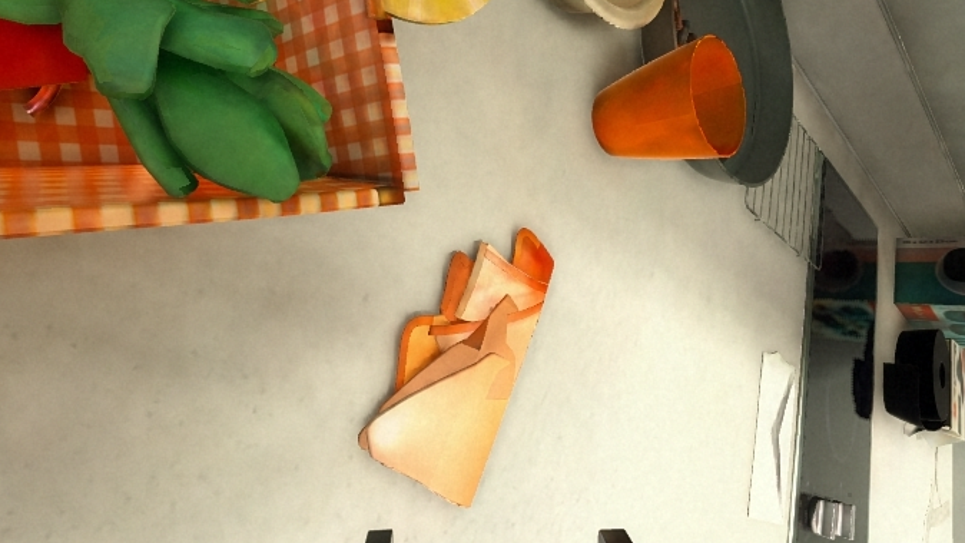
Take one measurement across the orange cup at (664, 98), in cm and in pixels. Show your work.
Actual size ≈ 7.0 cm
Opposite edges: (647, 63), (694, 158)
Apparent size = √((694 - 647)² + (158 - 63)²) = 106 px
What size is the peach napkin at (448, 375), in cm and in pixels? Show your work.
Actual size ≈ 13.0 cm
Opposite edges: (411, 478), (495, 248)
Apparent size = √((495 - 411)² + (478 - 248)²) = 245 px
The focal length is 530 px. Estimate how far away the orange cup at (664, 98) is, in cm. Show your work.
Depth = focal length · actual size / apparent size = 530 · 7.0 / 106 = 35.0 cm
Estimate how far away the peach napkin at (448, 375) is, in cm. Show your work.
Depth = focal length · actual size / apparent size = 530 · 13.0 / 245 = 28.1 cm
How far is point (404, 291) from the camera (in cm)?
27.4
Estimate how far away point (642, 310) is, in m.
0.42
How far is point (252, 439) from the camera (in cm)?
22.2
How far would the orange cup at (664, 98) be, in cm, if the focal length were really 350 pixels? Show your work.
Depth = focal length · actual size / apparent size = 350 · 7.0 / 106 = 23.1 cm
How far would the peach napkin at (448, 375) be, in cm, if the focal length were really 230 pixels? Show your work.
Depth = focal length · actual size / apparent size = 230 · 13.0 / 245 = 12.2 cm
